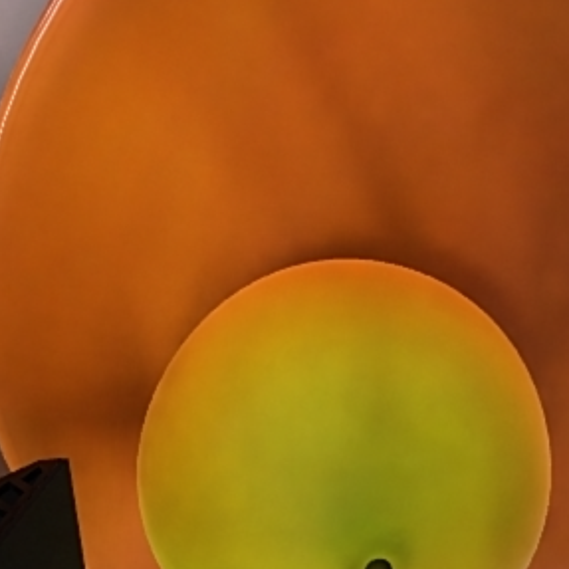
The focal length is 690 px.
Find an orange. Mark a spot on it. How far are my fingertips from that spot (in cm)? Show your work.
Where the fingertips would meet: pixel (353, 485), depth ≈ 12.4 cm
Orange: pixel (363, 524), depth ≈ 9.9 cm
Forward = object depth - fingertip depth = 9.9 - 12.4 = -2.5 cm
Right of the fingertips ≈ 0.1 cm
Down from the fingertips ≈ 0.1 cm
Straight-line distance = √(forward² + right² + down²) = √((-2.5)² + 0.1² + 0.1²) = 2.5 cm
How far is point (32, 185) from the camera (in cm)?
11.6
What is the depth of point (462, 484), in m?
0.102
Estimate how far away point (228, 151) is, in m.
0.130
